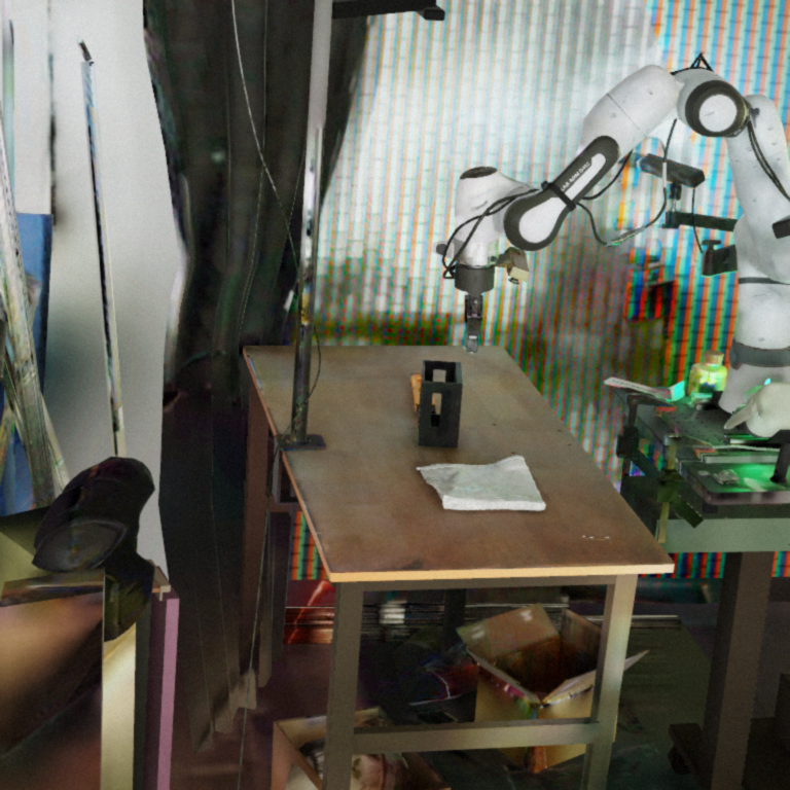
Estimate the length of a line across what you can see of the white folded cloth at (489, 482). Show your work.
Actual size ~ 20.3 cm
Endpoints: (425, 482), (534, 483)
Apparent size = sqrt((534 - 425)**2 + (483 - 482)**2) = 109 px
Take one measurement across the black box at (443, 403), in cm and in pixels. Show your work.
Actual size ~ 8.2 cm
Endpoints: (418, 402), (460, 405)
Apparent size = sqrt((460 - 418)**2 + (405 - 402)**2) = 42 px
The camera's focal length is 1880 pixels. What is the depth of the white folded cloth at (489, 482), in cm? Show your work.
Distance from the camera = focal length * actual size / apparent size = 1880 * 20.3 / 109 = 350.1 cm
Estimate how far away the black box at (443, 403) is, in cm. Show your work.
Distance from the camera = focal length * actual size / apparent size = 1880 * 8.2 / 42 = 367.0 cm
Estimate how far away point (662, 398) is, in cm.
388.4
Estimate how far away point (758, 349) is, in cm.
365.1
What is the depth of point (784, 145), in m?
3.53
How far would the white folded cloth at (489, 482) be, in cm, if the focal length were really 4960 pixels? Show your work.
Distance from the camera = focal length * actual size / apparent size = 4960 * 20.3 / 109 = 923.7 cm
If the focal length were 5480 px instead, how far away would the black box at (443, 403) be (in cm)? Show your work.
Distance from the camera = focal length * actual size / apparent size = 5480 * 8.2 / 42 = 1069.9 cm
